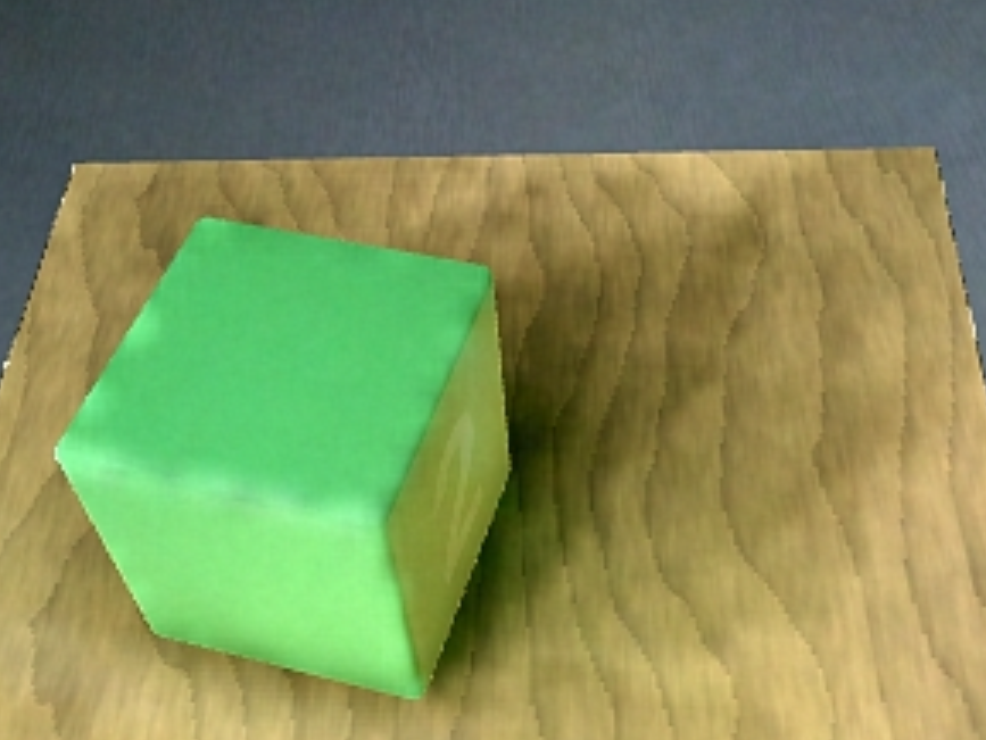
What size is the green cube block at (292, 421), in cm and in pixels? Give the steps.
Real size ~ 4.0 cm
Endpoints: (234, 654), (338, 238)
Size in the image = sqrt((338 - 234)**2 + (654 - 238)**2) = 429 px
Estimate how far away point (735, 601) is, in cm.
12.9
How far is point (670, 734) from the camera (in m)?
0.12
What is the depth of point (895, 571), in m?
0.13
